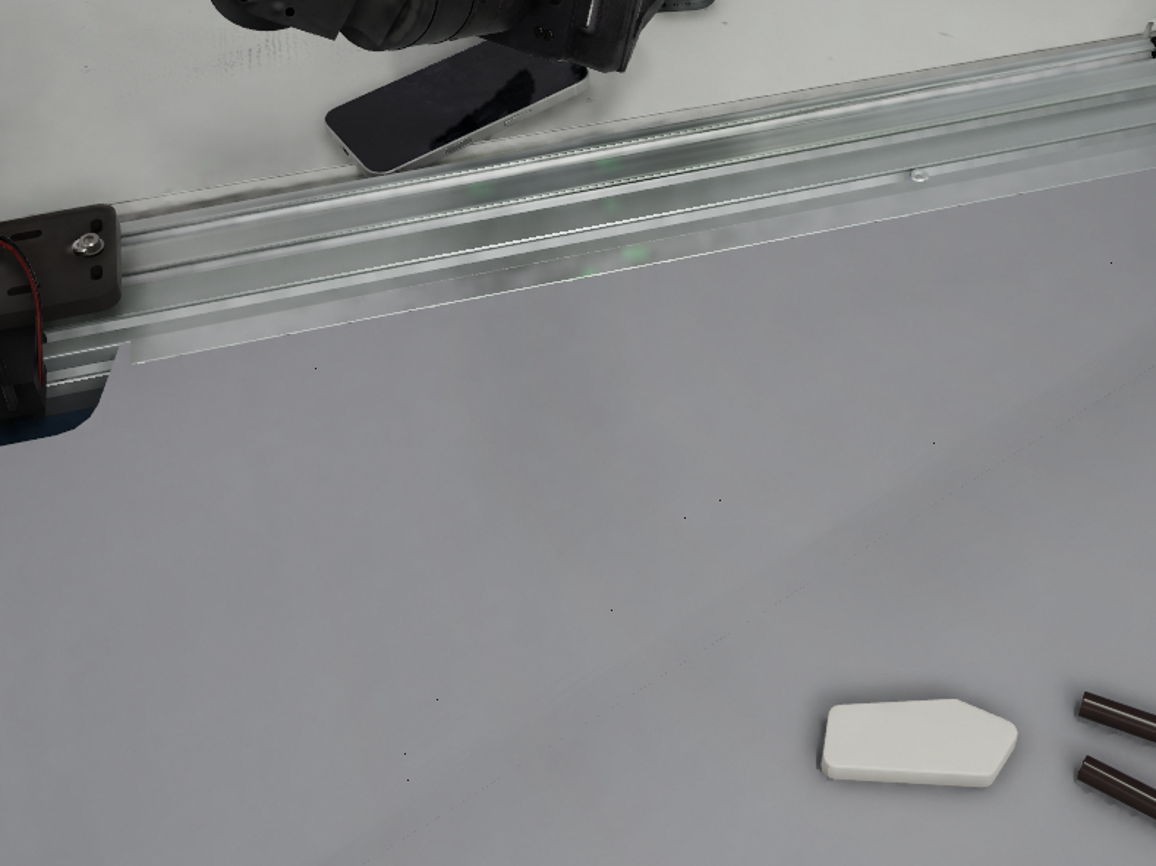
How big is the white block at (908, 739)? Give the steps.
Actual size ≈ 7.1 cm
Edges: (825, 735), (1015, 745)
Apparent size = √((1015 - 825)² + (745 - 735)²) = 190 px
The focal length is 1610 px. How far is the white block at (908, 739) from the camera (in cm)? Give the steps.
Depth = focal length × actual size / apparent size = 1610 × 7.1 / 190 = 60.2 cm
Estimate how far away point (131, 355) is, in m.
0.788
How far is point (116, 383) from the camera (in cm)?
77.6
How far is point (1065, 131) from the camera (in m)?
0.882
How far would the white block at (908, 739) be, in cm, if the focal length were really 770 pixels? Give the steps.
Depth = focal length × actual size / apparent size = 770 × 7.1 / 190 = 28.8 cm
